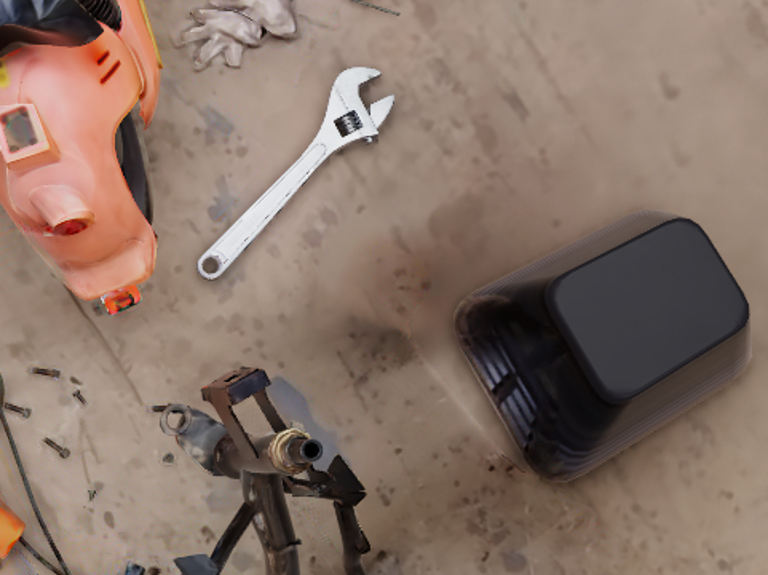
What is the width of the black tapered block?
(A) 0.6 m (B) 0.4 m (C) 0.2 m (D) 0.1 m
B
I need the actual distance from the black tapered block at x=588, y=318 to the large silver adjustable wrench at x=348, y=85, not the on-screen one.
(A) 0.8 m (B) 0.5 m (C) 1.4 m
B
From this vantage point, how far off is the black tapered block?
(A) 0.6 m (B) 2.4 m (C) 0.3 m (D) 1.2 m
B
